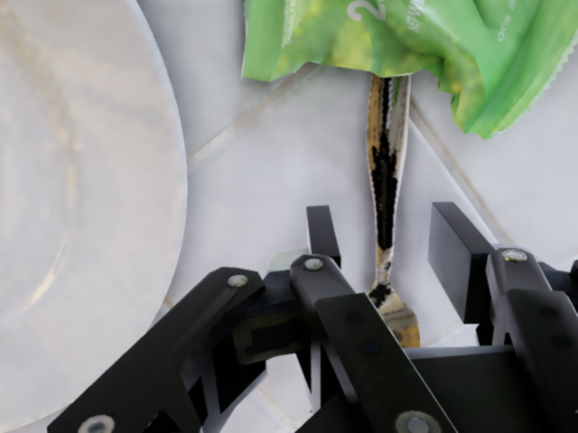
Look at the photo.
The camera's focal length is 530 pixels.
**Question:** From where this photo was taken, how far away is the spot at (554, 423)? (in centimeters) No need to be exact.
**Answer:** 7 cm.

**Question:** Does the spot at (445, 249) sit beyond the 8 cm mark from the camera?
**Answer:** Yes.

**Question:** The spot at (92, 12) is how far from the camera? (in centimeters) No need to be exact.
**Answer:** 14 cm.

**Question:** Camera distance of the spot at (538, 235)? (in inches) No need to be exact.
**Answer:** 7 in.

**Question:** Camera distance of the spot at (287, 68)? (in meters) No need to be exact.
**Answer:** 0.15 m.

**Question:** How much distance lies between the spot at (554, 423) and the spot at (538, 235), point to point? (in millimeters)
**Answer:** 128 mm.

